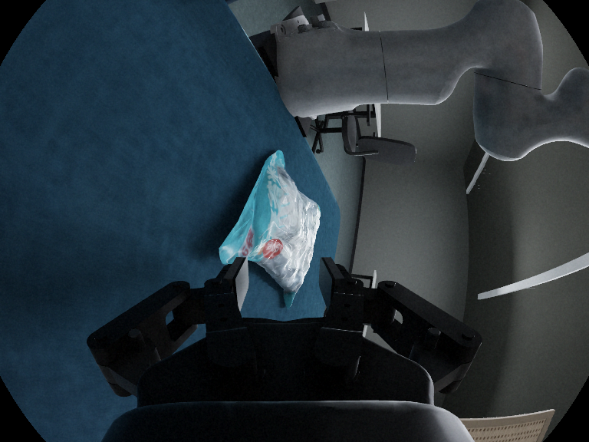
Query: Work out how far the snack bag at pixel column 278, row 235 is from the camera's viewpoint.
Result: Around 241 mm
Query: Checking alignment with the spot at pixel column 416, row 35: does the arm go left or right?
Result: Right
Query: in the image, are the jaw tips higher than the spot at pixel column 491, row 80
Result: No
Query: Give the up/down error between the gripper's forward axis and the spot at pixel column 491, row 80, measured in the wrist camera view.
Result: Up: 206 mm
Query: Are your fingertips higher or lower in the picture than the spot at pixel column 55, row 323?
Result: Higher
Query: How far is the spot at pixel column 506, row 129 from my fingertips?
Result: Around 330 mm
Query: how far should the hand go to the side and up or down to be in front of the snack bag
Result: Left: 5 mm, then up: 2 mm
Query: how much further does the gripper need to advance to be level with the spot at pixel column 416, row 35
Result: Around 80 mm
